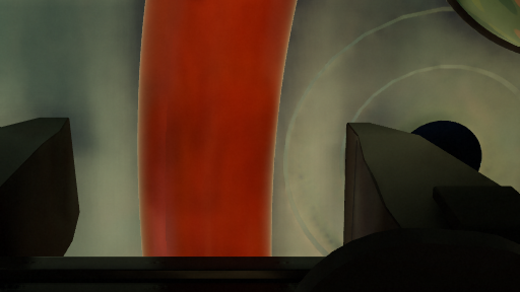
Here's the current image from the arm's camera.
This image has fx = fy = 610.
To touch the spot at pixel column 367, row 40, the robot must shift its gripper 1.2 in to the right, 1.0 in up and 0.6 in forward.
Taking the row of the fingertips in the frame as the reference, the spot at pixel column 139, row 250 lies below it.
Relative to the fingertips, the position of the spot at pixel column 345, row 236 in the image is lower.
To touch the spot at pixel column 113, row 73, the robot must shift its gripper 0.8 in to the left, 0.7 in up and 0.5 in forward.
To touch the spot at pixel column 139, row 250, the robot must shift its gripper 0.7 in to the left, 0.9 in down and 0.6 in forward.
